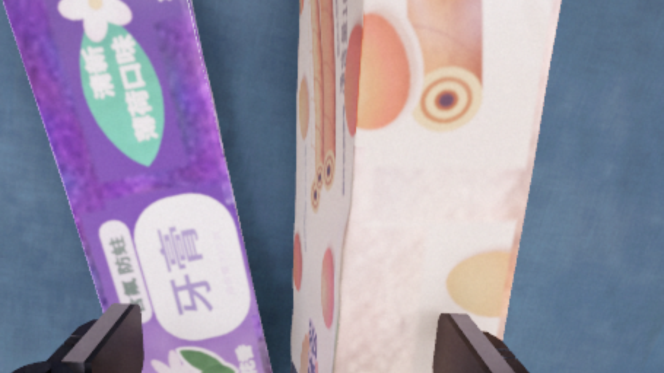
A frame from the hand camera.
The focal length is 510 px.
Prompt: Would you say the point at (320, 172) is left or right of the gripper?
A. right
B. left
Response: A

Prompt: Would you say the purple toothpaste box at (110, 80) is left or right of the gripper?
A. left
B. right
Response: A

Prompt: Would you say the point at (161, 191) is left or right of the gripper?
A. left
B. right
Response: A

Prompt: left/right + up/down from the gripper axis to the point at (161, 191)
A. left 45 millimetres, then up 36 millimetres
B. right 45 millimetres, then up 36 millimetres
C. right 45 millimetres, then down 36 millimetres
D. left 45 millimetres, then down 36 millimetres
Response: A

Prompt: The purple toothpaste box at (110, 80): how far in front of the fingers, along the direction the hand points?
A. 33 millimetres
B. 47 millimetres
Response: A

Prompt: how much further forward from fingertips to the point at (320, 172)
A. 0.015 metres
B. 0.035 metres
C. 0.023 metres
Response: B

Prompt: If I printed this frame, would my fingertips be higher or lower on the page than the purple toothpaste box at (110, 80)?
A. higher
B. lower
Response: B

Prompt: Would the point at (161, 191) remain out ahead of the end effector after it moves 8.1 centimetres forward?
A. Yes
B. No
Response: B

